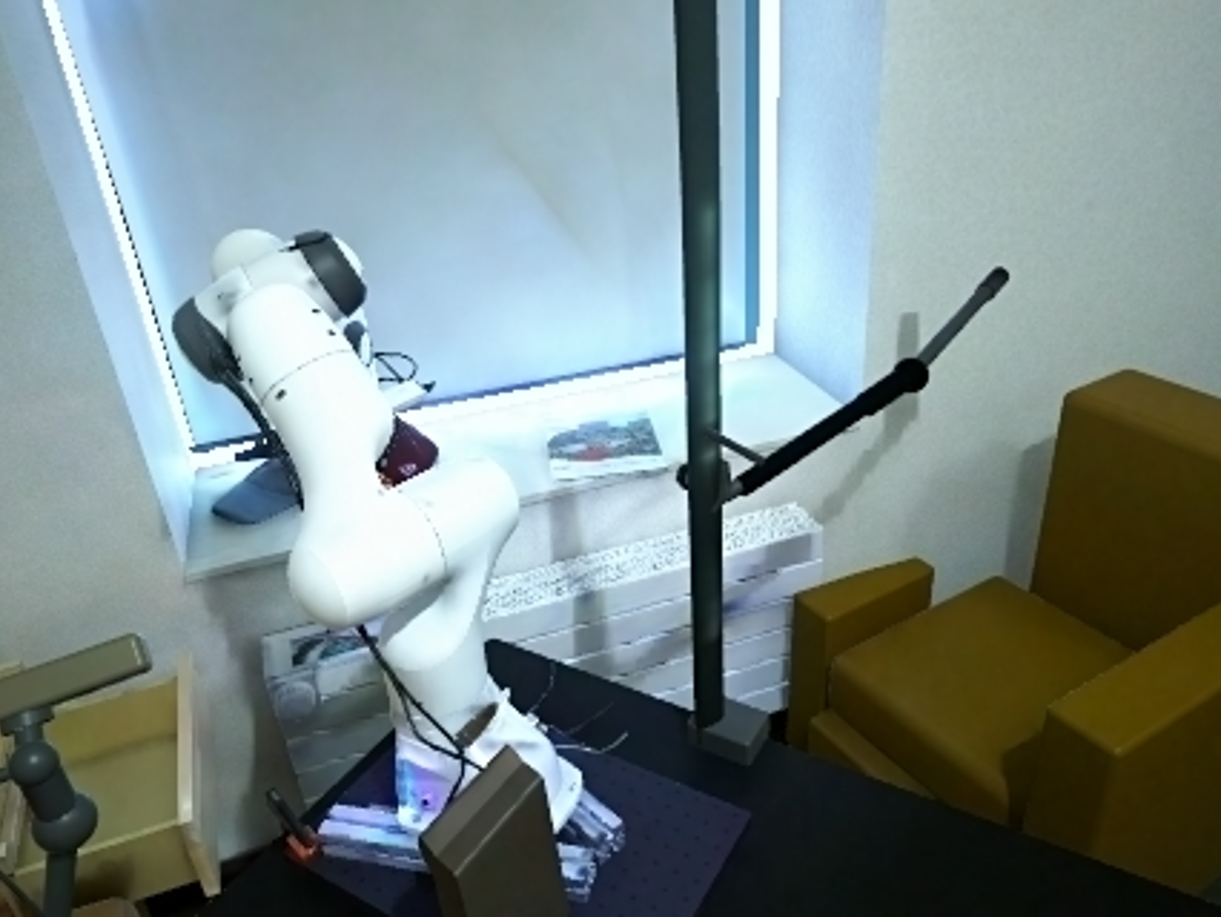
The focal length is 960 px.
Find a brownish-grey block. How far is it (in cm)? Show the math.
Location: (488, 829)
Edge pixels: (421, 853), (552, 827)
Span in pixels = sqrt((552 - 421)^2 + (853 - 827)^2) = 134 px
Physical span: about 12.0 cm
Distance = focal length * physical span / span in pixels = 960 * 12.0 / 134 = 86.0 cm
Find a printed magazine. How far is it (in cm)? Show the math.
Location: (626, 437)
Edge pixels: (547, 449), (656, 436)
Span in pixels = sqrt((656 - 547)^2 + (449 - 436)^2) = 110 px
Physical span: about 21.9 cm
Distance = focal length * physical span / span in pixels = 960 * 21.9 / 110 = 191.1 cm
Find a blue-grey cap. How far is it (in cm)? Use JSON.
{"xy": [270, 491], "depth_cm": 178.7}
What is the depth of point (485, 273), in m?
1.971
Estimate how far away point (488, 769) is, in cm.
87.0
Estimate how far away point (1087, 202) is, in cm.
189.2
